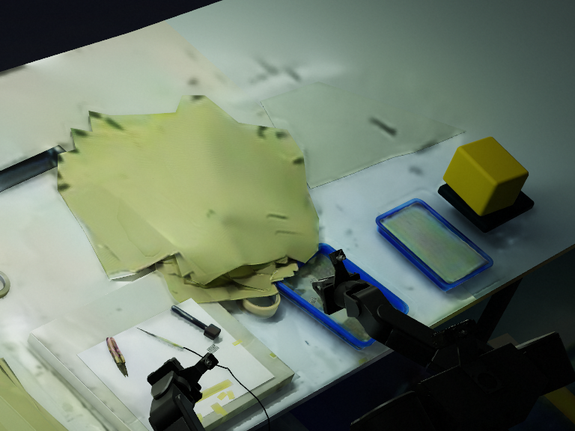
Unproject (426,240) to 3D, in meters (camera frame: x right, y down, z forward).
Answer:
(0.337, 0.061, 4.873)

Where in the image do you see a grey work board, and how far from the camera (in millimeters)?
(61, 336), 4243 millimeters

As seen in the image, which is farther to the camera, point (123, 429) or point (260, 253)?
point (260, 253)

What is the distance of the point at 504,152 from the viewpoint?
16.337 feet

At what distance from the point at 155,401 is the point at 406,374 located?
1.397 m

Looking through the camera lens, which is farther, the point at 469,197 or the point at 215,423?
the point at 469,197

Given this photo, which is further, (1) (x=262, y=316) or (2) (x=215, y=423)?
(1) (x=262, y=316)

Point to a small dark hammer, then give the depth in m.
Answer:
(209, 330), 4.370 m

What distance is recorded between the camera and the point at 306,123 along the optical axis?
5105 millimetres

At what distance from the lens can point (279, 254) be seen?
181.38 inches

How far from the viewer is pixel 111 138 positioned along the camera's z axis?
4.790 metres

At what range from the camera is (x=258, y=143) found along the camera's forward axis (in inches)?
194.05

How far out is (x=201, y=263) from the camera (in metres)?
4.499

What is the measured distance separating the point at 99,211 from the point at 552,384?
3.982 feet

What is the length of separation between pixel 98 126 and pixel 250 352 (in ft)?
2.493

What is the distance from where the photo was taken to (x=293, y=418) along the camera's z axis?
4820 mm

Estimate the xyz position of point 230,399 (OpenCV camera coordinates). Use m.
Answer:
(-0.121, 0.391, 4.263)

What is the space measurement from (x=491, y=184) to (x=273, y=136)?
0.551 metres

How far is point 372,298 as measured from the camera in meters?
4.330

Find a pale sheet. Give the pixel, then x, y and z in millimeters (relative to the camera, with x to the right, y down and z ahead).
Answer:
[332, 135], at (115, -204, 5106)
